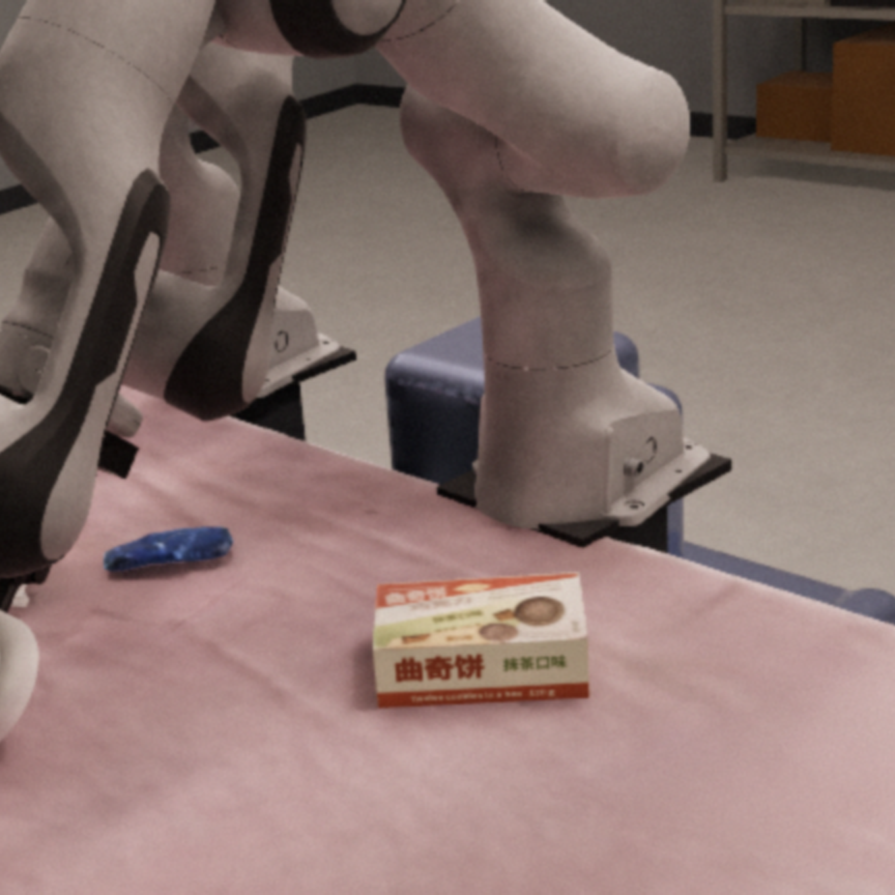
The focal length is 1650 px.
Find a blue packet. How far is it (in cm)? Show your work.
Pixel: (218, 545)
Endpoints: (104, 555), (232, 539)
Size in the image = sqrt((232 - 104)^2 + (555 - 539)^2) = 129 px
Physical size: about 11.2 cm
Depth = focal length * physical size / size in the image = 1650 * 11.2 / 129 = 143.3 cm
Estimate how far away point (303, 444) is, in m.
1.63
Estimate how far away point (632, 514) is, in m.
1.39
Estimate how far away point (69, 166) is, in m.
0.98
